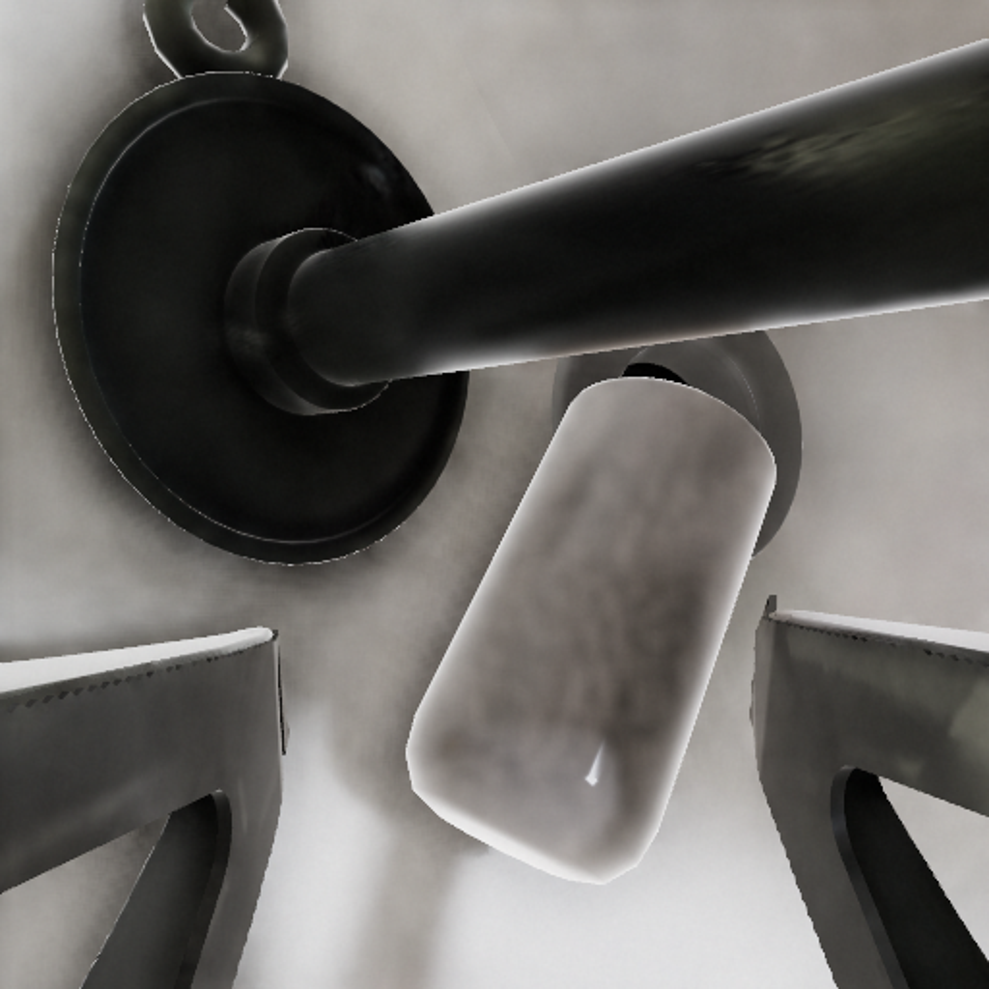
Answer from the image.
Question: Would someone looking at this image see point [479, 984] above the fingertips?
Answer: no

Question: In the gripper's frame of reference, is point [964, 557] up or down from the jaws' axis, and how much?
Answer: 1.0 centimetres down

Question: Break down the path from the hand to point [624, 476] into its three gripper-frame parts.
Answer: 1.2 centimetres right; 1.7 centimetres up; 1.4 centimetres forward

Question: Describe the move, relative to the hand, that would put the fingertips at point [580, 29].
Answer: 1.0 centimetres right; 7.4 centimetres up; 6.2 centimetres forward

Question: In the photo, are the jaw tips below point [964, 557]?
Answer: yes

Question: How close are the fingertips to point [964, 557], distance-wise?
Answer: around 10.5 centimetres

